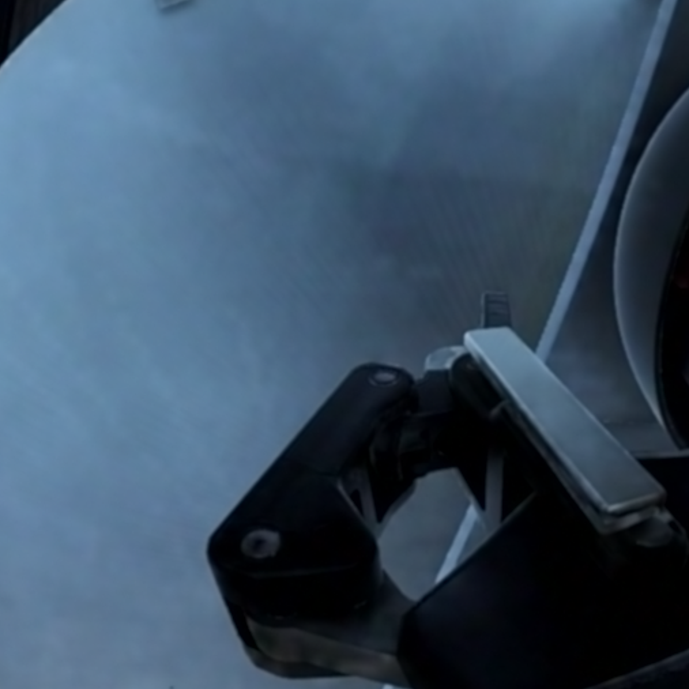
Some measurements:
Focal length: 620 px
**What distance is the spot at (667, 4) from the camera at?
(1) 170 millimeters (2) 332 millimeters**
(1)

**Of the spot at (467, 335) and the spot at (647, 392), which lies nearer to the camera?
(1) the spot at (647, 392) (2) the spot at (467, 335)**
(2)

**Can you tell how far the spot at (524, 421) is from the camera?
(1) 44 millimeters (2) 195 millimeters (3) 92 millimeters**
(3)

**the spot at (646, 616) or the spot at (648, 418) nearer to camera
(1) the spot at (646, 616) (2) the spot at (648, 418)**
(1)

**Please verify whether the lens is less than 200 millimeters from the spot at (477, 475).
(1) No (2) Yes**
(2)

